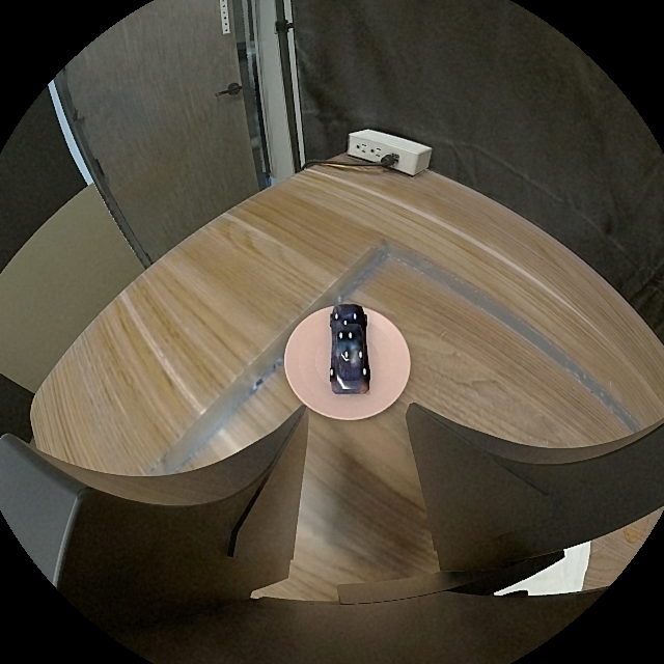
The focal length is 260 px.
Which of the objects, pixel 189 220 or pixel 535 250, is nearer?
pixel 535 250

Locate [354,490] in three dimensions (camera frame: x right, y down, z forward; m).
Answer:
(0.015, 0.107, 0.153)

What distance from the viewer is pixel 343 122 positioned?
0.422 metres

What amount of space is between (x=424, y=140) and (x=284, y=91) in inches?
11.95

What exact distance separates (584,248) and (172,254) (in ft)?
2.106

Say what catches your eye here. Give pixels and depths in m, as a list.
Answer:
- white box [413,156]: 0.341 m

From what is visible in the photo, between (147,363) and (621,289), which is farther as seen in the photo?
(621,289)

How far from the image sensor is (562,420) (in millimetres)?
168

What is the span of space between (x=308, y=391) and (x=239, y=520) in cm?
15.1

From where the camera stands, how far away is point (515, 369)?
0.197 m

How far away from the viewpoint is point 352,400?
18.2 centimetres

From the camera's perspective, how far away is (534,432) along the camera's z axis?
166 mm

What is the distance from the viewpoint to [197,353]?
206 mm

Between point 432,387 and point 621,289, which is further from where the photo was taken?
point 621,289

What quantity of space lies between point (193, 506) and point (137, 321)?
28.0 centimetres

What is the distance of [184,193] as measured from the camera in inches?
47.92

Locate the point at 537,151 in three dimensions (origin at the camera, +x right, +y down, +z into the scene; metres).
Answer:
(0.316, -0.276, 0.239)

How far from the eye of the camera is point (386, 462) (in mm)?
163
